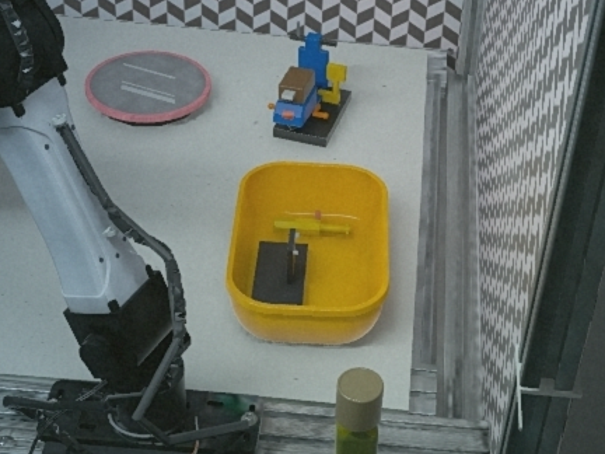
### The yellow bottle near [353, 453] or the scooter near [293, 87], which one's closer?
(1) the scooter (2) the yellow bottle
2

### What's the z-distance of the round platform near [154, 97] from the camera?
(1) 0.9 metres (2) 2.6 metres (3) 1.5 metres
3

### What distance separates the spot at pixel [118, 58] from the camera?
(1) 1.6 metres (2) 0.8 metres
1

